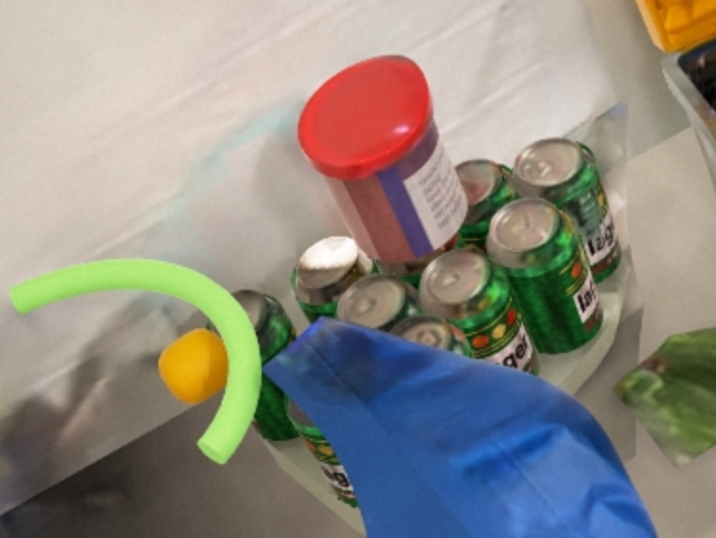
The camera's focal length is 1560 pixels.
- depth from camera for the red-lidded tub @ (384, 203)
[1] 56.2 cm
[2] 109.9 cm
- 2
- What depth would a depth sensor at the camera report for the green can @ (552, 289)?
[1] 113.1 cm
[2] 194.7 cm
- 1
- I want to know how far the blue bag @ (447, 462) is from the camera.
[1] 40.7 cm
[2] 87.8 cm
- 2
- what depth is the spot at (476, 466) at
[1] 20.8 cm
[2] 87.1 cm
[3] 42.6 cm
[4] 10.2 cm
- 2
